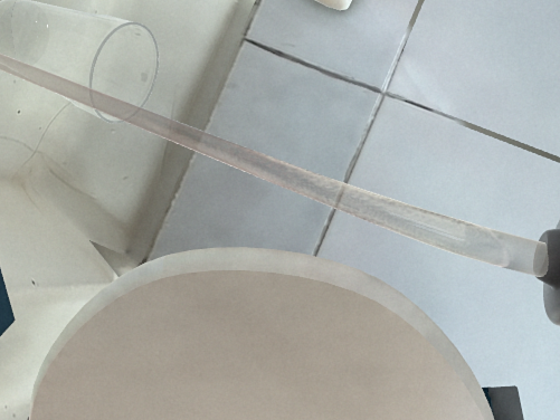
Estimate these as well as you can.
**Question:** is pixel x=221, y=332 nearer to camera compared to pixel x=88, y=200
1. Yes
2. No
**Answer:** 1

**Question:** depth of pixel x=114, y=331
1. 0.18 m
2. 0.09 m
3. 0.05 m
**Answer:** 2

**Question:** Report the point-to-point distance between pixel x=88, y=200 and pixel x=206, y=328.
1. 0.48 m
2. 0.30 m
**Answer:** 1

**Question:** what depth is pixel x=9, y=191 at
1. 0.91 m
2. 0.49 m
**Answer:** 2

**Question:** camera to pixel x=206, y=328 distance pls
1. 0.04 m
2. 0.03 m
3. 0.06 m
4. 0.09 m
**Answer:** 4

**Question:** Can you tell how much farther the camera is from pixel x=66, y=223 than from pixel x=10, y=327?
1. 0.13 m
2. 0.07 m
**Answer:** 1

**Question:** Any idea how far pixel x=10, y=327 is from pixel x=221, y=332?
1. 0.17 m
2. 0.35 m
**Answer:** 2

